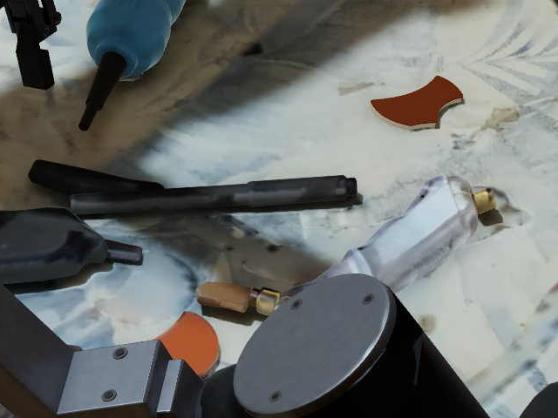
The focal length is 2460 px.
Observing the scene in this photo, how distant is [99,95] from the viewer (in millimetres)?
1284

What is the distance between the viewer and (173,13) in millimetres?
1343

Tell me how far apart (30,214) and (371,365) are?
1.668 ft

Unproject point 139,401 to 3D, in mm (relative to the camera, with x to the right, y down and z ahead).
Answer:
(-44, 61, 773)

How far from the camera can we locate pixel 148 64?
132.0 centimetres

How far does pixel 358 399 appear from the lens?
0.740 m

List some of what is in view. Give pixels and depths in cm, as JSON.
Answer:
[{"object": "clear glass cutter", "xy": [432, 222], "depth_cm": 122.7}]

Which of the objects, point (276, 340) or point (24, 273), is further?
point (24, 273)

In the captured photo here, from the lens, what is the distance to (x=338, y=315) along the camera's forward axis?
0.763m

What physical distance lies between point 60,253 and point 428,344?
0.448 meters

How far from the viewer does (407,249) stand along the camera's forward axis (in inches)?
47.78

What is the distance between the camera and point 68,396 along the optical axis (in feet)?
2.580

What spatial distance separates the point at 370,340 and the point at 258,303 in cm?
44.6

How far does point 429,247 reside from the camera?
1.217 meters

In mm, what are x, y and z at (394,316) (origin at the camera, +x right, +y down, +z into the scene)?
(35, 33, 751)

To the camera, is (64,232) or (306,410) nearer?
(306,410)

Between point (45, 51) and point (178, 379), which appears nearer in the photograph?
point (178, 379)

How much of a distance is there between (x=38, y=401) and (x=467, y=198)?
0.498m
